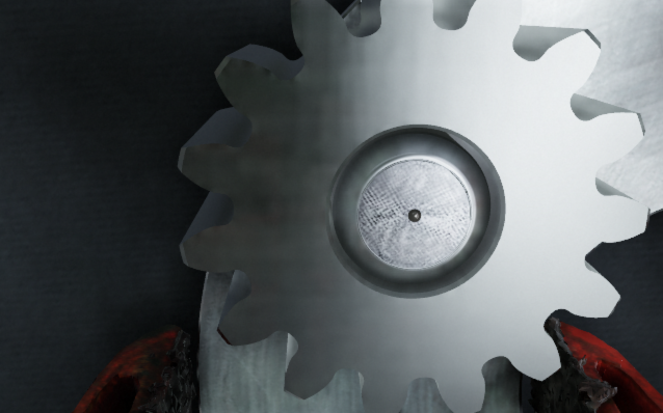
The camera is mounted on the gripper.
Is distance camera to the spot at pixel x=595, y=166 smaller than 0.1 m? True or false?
true

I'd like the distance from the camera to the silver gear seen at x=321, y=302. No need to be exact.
0.07 m

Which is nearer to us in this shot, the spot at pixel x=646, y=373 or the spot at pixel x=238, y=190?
the spot at pixel x=238, y=190

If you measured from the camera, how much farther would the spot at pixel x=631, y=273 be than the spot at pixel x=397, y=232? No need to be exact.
0.05 m

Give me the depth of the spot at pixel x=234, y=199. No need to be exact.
0.06 m

